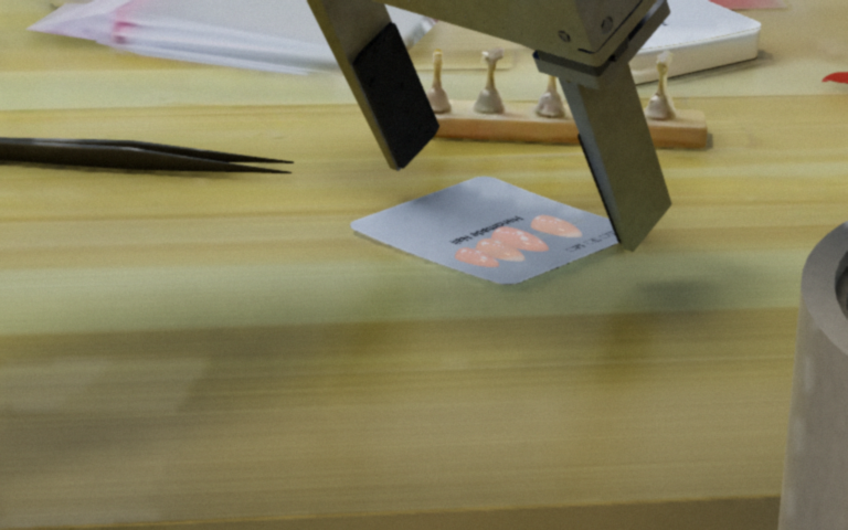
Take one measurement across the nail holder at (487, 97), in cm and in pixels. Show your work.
Real span ≈ 2.5 cm
Opposite edges: (489, 47), (489, 115)
Apparent span = 115 - 47 = 68 px
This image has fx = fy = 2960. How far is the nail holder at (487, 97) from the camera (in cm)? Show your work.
Distance = focal length · real span / apparent span = 2960 · 2.5 / 68 = 108.8 cm
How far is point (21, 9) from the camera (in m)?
1.226
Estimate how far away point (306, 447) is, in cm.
84.8
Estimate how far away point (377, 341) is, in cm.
92.1
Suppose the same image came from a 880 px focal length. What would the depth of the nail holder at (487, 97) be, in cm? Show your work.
Distance = focal length · real span / apparent span = 880 · 2.5 / 68 = 32.4 cm
